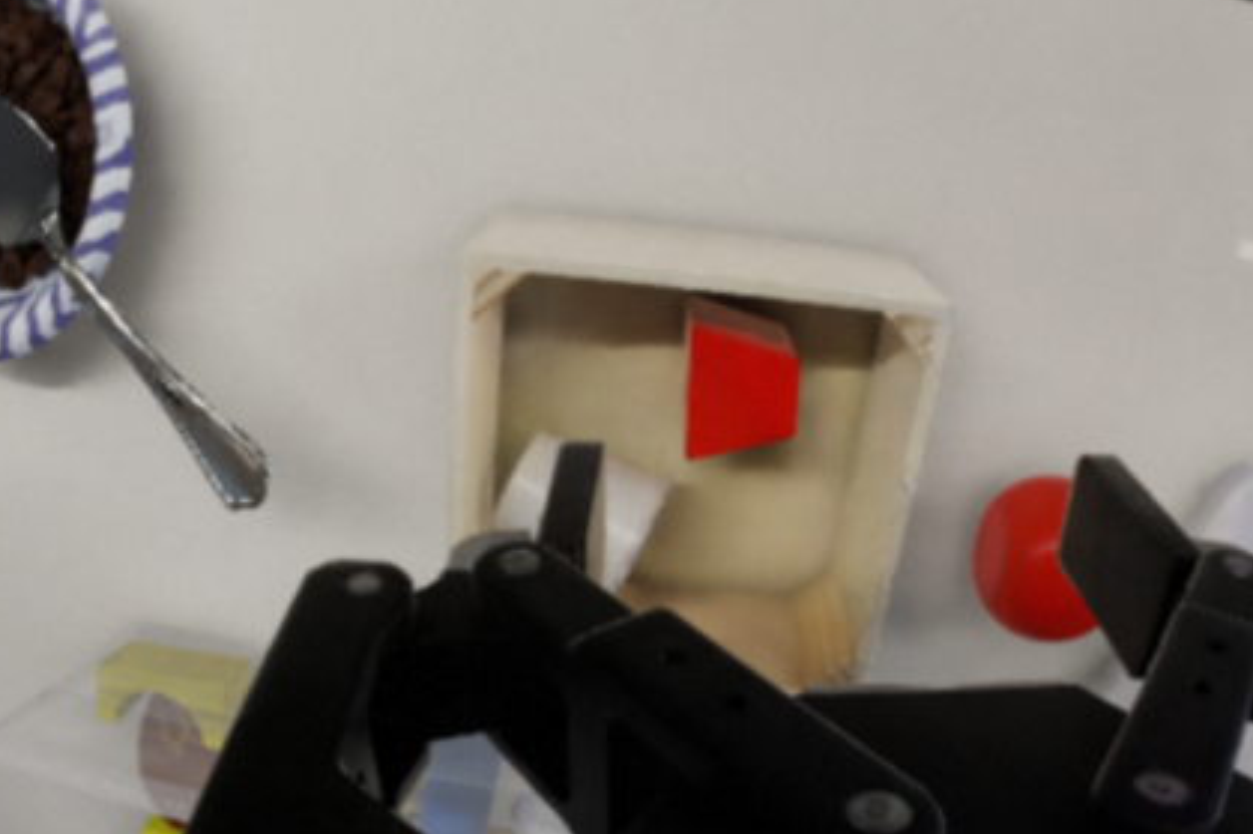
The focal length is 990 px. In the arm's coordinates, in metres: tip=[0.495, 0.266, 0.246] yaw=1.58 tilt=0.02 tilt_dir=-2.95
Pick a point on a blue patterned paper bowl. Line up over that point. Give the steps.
Blue patterned paper bowl: at (73, 55)
Going straight down, the gripper lands at: (760, 280)
Offset right in the image ≈ -0.230 m
Offset up in the image ≈ 0.078 m
Image right, in the arm's axes = (cos(yaw), sin(yaw)) = (cos(1.58), sin(1.58)) = (-0.009, 1.000)
Image up, in the arm's axes = (-sin(yaw), cos(yaw)) = (-1.000, -0.009)
Move = offset right · image right + offset up · image up = -0.230 · (-0.009, 1.000) + 0.078 · (-1.000, -0.009) = (-0.076, -0.231) m
Goal = tip + move = (0.495, 0.266) + (-0.076, -0.231) = (0.419, 0.035) m
Length of the move = √((-0.076)² + (-0.231)²) = 0.243 m
Lined up before moving (within 0.02 m)? 0.243 ≥ 0.02, so no
